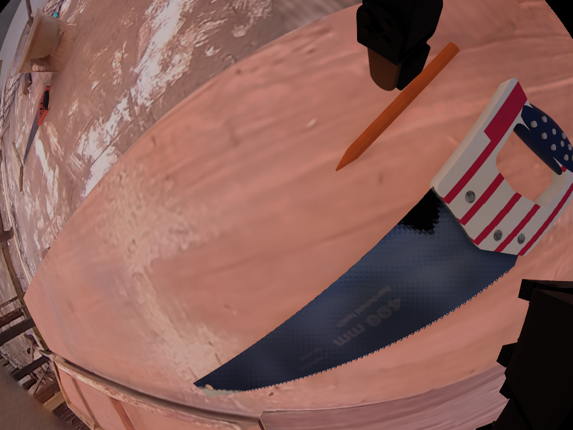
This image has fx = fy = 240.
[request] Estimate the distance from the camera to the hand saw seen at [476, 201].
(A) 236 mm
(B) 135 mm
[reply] (B) 135 mm
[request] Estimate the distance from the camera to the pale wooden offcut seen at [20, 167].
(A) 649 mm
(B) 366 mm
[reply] (A) 649 mm
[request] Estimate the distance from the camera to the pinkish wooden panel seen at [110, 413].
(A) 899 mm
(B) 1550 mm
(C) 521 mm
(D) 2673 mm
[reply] (C) 521 mm
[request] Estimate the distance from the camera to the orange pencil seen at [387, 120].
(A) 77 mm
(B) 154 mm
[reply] (B) 154 mm
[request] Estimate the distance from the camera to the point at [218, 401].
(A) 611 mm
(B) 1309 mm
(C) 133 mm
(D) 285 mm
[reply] (D) 285 mm
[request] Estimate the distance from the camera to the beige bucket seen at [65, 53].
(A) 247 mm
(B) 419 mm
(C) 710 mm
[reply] (B) 419 mm
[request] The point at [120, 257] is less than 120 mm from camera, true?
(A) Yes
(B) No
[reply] (B) No
